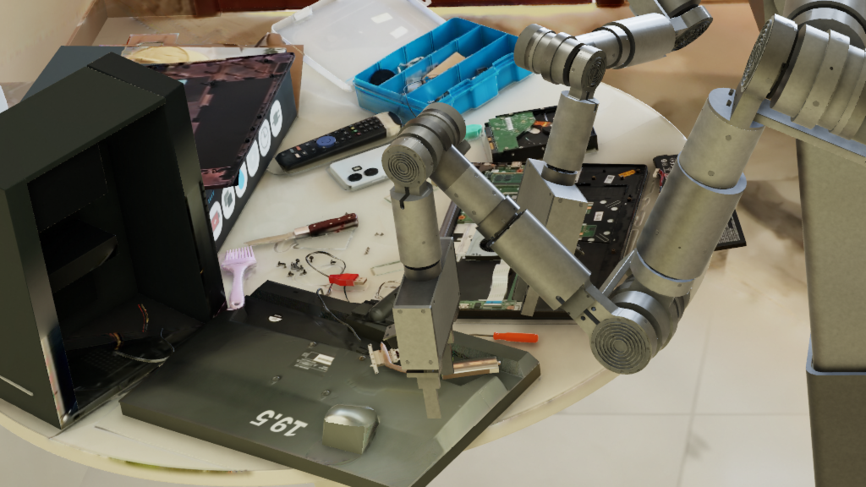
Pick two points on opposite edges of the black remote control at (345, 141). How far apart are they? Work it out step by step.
Physical size ≈ 18.7 cm
Endpoints: (280, 167), (401, 120)
Size in the image = sqrt((401 - 280)^2 + (167 - 120)^2) = 130 px
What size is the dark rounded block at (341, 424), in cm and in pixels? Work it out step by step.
Physical size ≈ 6.1 cm
Endpoints: (323, 420), (373, 433)
Size in the image = sqrt((373 - 323)^2 + (433 - 420)^2) = 52 px
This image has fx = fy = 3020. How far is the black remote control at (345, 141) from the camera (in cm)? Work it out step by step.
Depth = focal length * physical size / size in the image = 3020 * 18.7 / 130 = 434.4 cm
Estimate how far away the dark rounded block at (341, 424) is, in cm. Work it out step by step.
Depth = focal length * physical size / size in the image = 3020 * 6.1 / 52 = 354.3 cm
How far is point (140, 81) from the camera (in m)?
3.717
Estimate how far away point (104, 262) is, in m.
3.750
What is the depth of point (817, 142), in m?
3.248
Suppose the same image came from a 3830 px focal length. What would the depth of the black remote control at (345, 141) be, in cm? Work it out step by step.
Depth = focal length * physical size / size in the image = 3830 * 18.7 / 130 = 550.9 cm
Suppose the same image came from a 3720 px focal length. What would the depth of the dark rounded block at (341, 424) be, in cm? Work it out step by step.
Depth = focal length * physical size / size in the image = 3720 * 6.1 / 52 = 436.4 cm
